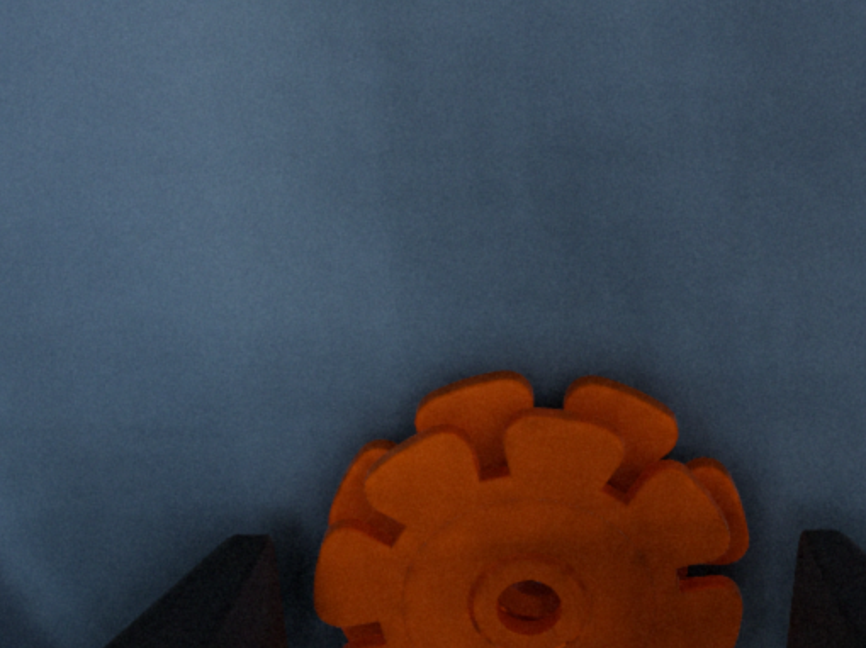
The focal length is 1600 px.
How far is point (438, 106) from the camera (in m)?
0.107
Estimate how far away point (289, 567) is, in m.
0.124
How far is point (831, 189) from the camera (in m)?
0.111
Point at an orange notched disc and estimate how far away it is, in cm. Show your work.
Pixel: (624, 591)
Edge pixels: (338, 627), (721, 555)
Apparent size = sqrt((721 - 338)^2 + (627 - 555)^2) = 390 px
Real size: about 3.0 cm
Depth = focal length * real size / apparent size = 1600 * 3.0 / 390 = 12.3 cm
